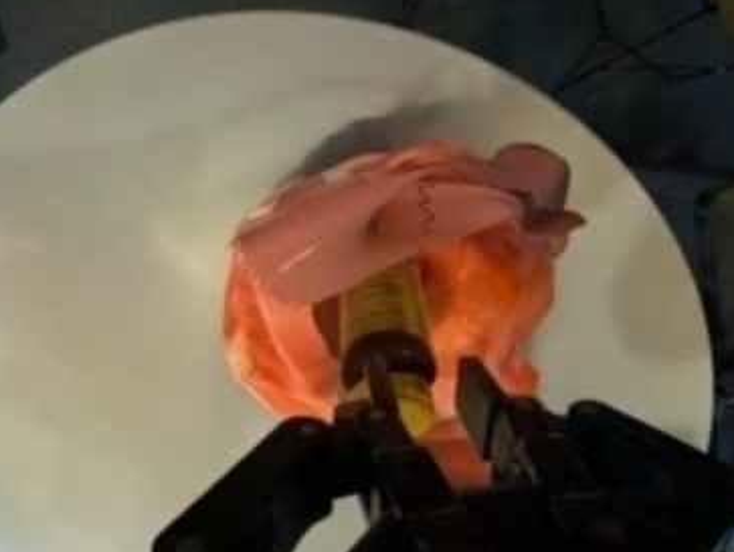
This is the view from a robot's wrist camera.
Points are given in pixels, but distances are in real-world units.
Distance from the spot at pixel 472,19 to the spot at pixel 306,544? No need to be exact.
138 centimetres
Does the spot at pixel 168,13 lie beyond 62 centimetres of the camera? (yes/no)
Yes
the depth at the spot at pixel 77,300? No need to be exact.
30 centimetres
Report the depth value at the spot at pixel 472,19. No need to be exact.
125 centimetres
How far does the spot at pixel 170,253 lie from the point of view of this shot? No need to be exact.
30 centimetres
How far is the spot at pixel 168,13 to the spot at pixel 500,251? No need to be exact.
133 centimetres
